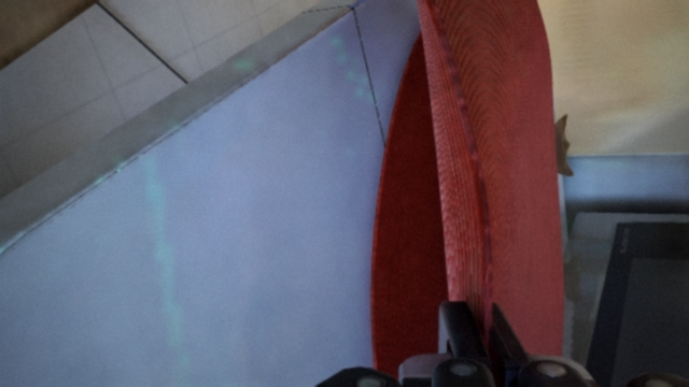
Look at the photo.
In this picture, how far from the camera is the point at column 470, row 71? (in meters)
0.285
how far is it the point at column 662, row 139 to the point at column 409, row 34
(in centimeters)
52.7
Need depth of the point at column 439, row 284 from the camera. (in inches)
16.4
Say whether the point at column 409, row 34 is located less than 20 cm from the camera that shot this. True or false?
false
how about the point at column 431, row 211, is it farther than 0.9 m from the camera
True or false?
false
